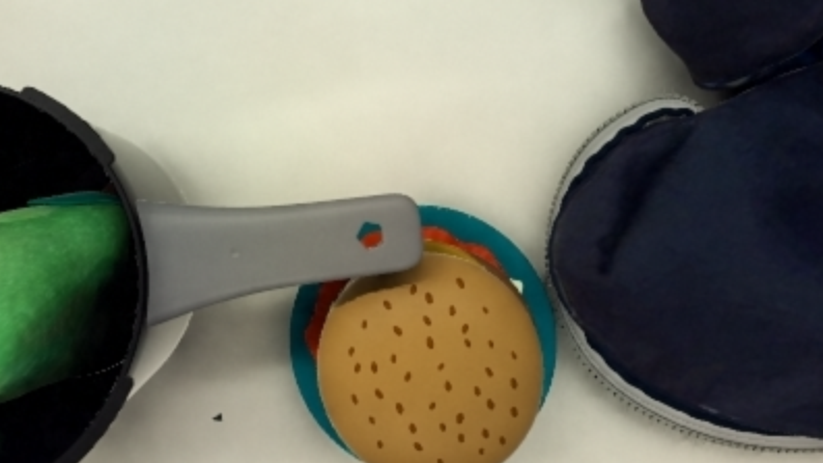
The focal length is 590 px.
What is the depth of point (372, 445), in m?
0.17
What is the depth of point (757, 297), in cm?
19.9
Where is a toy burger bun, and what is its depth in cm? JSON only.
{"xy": [426, 414], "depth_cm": 16.4}
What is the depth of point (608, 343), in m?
0.21
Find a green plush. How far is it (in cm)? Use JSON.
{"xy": [13, 281], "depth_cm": 18.1}
